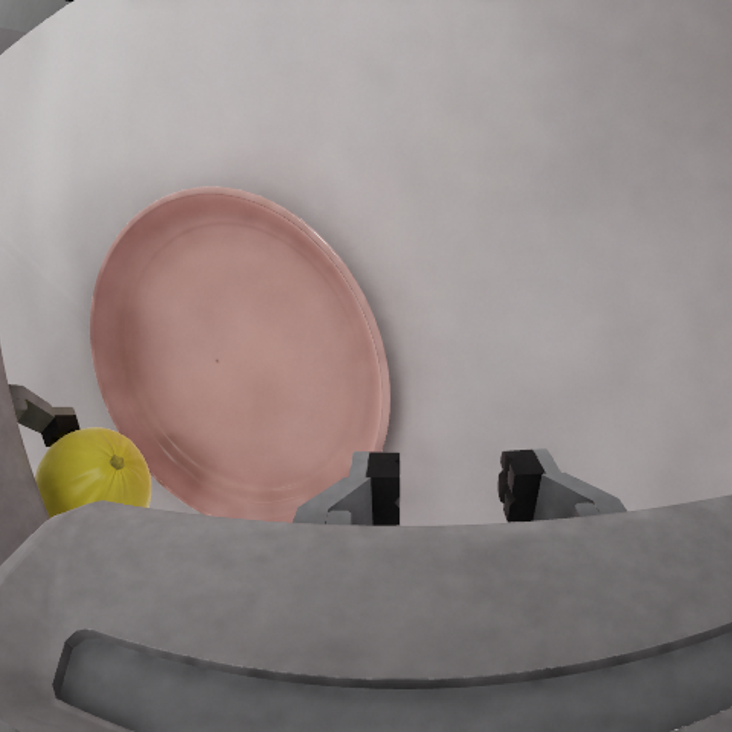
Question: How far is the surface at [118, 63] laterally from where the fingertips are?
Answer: left: 19.8 cm

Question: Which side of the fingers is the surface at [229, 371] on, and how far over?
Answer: left: 11.3 cm

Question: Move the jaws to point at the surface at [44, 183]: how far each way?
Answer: left: 28.1 cm and up: 13.2 cm

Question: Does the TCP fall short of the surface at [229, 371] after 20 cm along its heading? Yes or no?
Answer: no

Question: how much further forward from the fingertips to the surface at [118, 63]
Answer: approx. 12.1 cm

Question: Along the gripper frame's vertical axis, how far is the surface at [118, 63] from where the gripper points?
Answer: up: 19.9 cm

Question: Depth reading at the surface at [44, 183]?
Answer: approx. 22.6 cm

